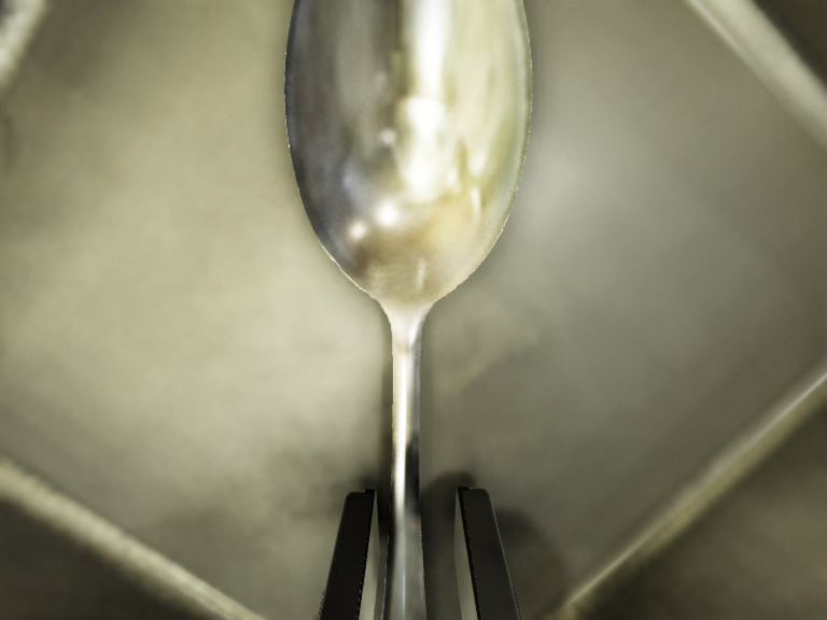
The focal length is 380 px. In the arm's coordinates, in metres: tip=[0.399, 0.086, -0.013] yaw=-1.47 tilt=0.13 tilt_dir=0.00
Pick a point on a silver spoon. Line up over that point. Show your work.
Silver spoon: pixel (417, 73)
Spot straight below the gripper: (416, 505)
Error right in the picture ~ 0.000 m
Error up in the picture ~ 0.093 m
Picture right, in the arm's axes = (cos(yaw), sin(yaw)) = (cos(-1.47), sin(-1.47)) = (0.101, -0.995)
Picture up, in the arm's axes = (-sin(yaw), cos(yaw)) = (0.995, 0.101)
Move = error right * picture right + error up * picture up = 0.000 * (0.101, -0.995) + 0.093 * (0.995, 0.101) = (0.093, 0.009) m
Target = tip + move = (0.399, 0.086) + (0.093, 0.009) = (0.492, 0.095) m
Distance to move = sqrt(0.093**2 + 0.009**2) = 0.093 m
Lined up before moving (within 0.02 m)? 0.093 >= 0.02, so no
